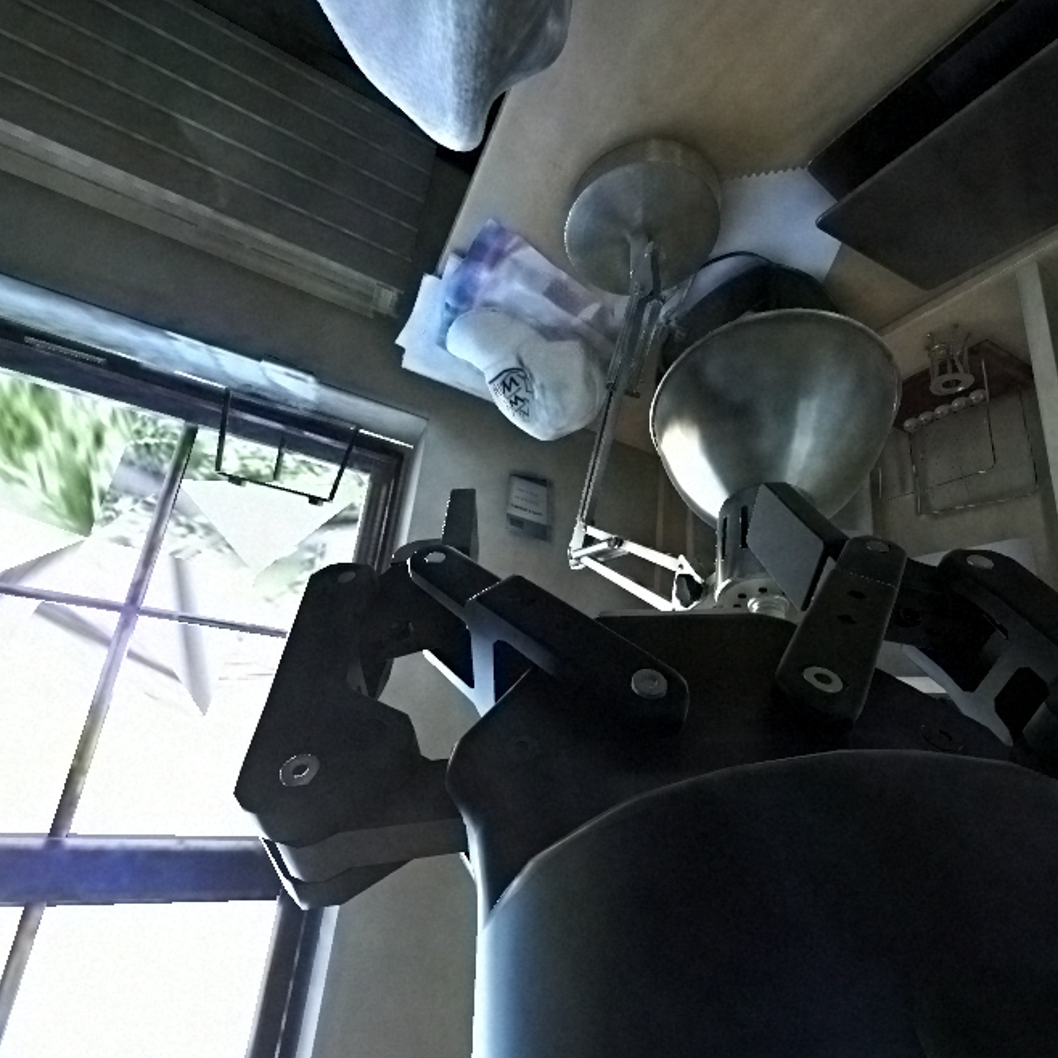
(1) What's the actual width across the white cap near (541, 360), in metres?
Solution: 0.15 m
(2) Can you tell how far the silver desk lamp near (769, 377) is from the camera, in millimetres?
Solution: 279 mm
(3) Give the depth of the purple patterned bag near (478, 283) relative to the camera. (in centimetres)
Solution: 70 cm
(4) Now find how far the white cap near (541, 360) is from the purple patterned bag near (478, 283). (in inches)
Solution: 5 in
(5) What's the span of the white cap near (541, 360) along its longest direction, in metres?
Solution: 0.23 m
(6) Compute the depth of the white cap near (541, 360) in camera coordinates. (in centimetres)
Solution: 77 cm
